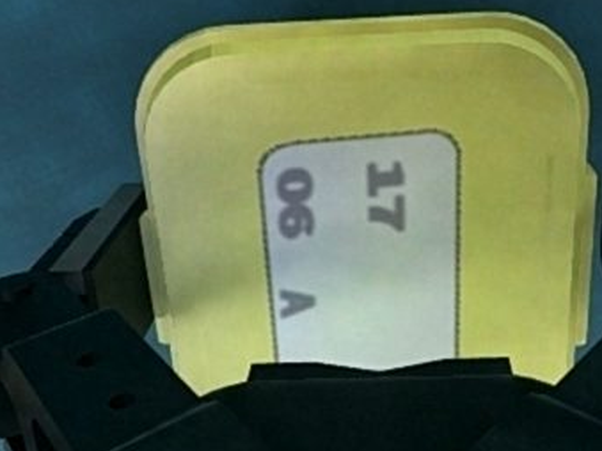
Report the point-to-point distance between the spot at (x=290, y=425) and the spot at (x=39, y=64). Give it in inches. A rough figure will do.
Around 5 inches.
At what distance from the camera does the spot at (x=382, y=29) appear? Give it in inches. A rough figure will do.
Close to 5 inches.
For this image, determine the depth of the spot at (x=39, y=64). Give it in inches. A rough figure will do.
Roughly 8 inches from the viewpoint.
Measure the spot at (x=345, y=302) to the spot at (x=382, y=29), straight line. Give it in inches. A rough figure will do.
It's about 2 inches.
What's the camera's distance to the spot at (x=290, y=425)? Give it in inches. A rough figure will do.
Somewhere near 3 inches.
